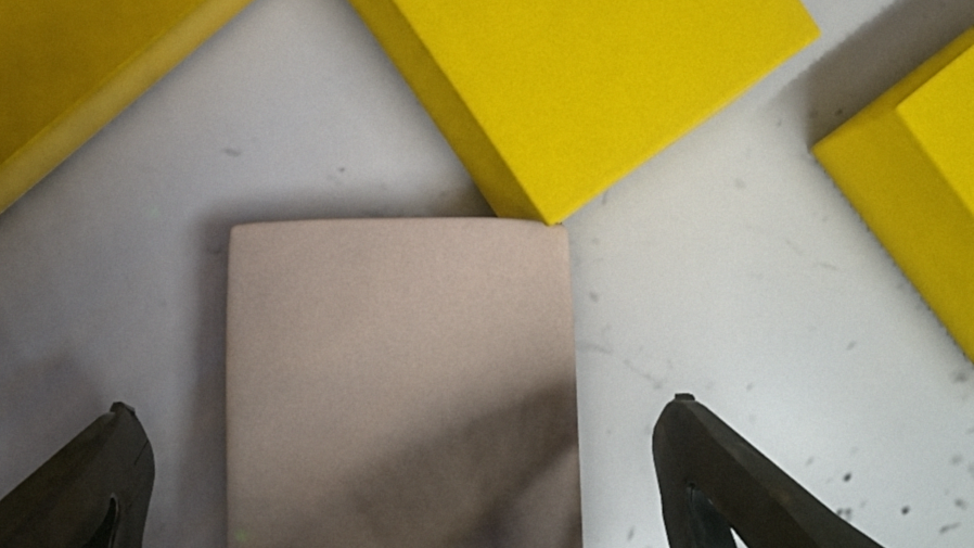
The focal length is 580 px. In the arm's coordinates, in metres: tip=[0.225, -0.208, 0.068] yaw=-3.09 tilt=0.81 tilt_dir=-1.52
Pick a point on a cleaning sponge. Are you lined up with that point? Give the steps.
Cleaning sponge: pixel (366, 328)
Going straight down, the gripper lands at: (403, 418)
Error right in the picture ≈ -0.007 m
Error up in the picture ≈ 0.018 m
Picture right, in the arm's axes = (cos(yaw), sin(yaw)) = (cos(-3.09), sin(-3.09)) = (-0.999, -0.052)
Picture up, in the arm's axes = (-sin(yaw), cos(yaw)) = (0.052, -0.999)
Move = error right × picture right + error up × picture up = -0.007 × (-0.999, -0.052) + 0.018 × (0.052, -0.999) = (0.008, -0.018) m
Target = tip + move = (0.225, -0.208) + (0.008, -0.018) = (0.233, -0.226) m
Length of the move = √(0.008² + (-0.018)²) = 0.01970 m
Lined up (within 0.02 m)? 0.01970 < 0.02, so yes
